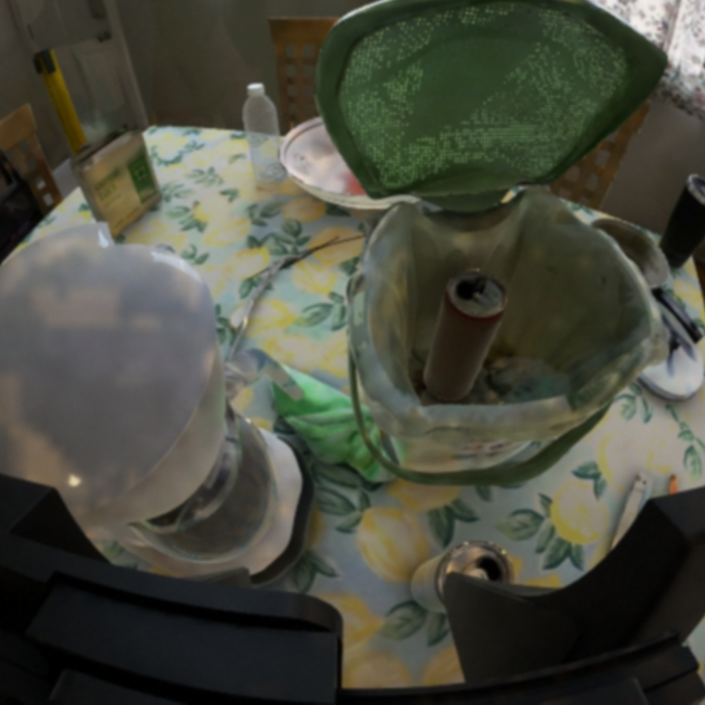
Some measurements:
- end effector advance needed to reach the can at <455, 354>: 26 cm
- point <619, 354> in-plane fingertip correction: Right 26 cm, up 1 cm
- gap fingertips the pale green container at <534, 376>: 41 cm
- end effector tip to point <361, 557> distance: 29 cm
- gap fingertips point <150, 314>: 14 cm
